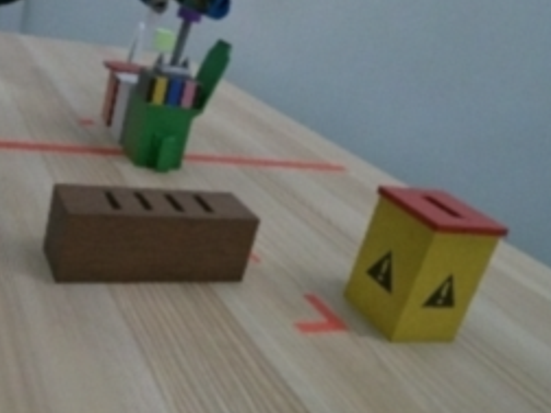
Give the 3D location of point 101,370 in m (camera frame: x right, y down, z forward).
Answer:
(-0.098, 0.092, 0.330)

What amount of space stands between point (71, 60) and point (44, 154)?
1.668 feet

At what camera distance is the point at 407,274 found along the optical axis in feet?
1.477

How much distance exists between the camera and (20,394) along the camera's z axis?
0.292 metres

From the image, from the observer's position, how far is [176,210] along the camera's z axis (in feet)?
1.379

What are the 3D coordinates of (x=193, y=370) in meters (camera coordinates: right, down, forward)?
(-0.051, 0.095, 0.359)

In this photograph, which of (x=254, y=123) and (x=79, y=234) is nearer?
(x=79, y=234)

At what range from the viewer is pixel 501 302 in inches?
23.17

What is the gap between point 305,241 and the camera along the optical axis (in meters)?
0.581

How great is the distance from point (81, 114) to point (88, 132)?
0.070 meters

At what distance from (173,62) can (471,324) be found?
0.353m

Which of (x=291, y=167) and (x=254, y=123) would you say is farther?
(x=254, y=123)

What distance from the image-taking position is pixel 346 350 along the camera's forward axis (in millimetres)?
435

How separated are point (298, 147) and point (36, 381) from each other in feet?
2.037

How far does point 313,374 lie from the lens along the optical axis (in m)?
0.398

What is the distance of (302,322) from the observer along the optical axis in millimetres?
450
